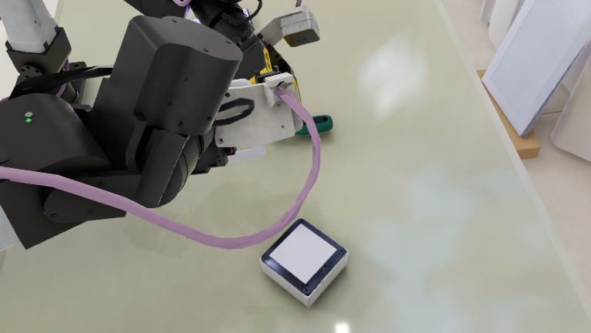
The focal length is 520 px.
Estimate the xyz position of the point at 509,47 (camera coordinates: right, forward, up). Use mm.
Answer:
(721, 1763, 400)

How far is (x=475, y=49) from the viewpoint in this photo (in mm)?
2084

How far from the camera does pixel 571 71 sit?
1.84m

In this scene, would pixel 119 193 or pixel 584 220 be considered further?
pixel 584 220

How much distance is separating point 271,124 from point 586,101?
1.41 meters

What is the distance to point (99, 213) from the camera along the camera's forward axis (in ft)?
1.07

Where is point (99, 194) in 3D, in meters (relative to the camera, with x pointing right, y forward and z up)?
(-0.107, 0.286, -0.015)

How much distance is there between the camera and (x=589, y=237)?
1.56m

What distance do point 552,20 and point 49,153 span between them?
5.357 feet

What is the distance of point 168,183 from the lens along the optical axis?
36.2 cm

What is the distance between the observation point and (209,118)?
13.74 inches

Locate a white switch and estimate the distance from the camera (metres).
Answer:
(308, 260), 0.676 metres

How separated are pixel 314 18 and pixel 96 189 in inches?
17.12

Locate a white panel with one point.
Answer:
[539,42]

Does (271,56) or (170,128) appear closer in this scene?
(170,128)

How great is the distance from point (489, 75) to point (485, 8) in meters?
0.38

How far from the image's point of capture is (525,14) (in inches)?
66.27

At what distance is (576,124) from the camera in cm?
162.3

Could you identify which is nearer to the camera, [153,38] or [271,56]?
[153,38]
